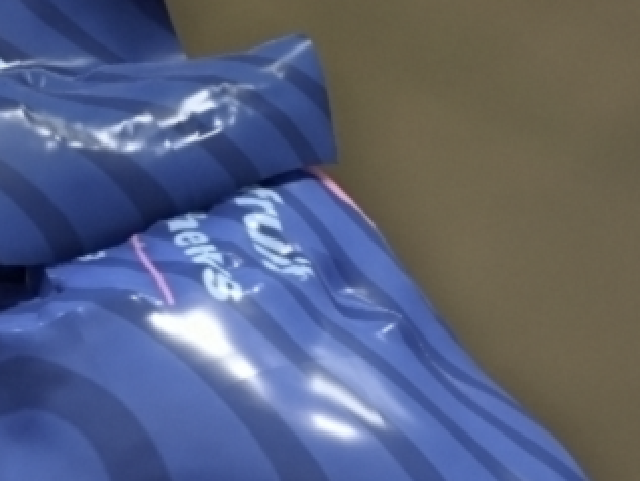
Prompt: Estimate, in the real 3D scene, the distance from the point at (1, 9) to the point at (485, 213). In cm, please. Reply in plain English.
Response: The point at (1, 9) and the point at (485, 213) sit about 6.8 centimeters from each other.

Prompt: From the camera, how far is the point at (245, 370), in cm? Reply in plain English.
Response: Measured from the camera, the point at (245, 370) is 47.5 centimeters away.

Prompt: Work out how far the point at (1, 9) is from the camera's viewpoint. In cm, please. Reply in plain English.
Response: Judging by eye, the point at (1, 9) is 53.0 centimeters from the camera.

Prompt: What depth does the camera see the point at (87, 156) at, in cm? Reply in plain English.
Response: In camera coordinates, the point at (87, 156) has a depth of 49.4 centimeters.

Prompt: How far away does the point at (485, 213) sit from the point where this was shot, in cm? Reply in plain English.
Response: Relative to the camera, the point at (485, 213) sits at a depth of 52.1 centimeters.

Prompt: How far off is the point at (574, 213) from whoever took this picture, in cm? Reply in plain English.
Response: The point at (574, 213) sits 52.1 centimeters from the camera.

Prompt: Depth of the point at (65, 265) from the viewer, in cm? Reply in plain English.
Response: The z-distance from the camera to the point at (65, 265) is 49.2 centimeters.

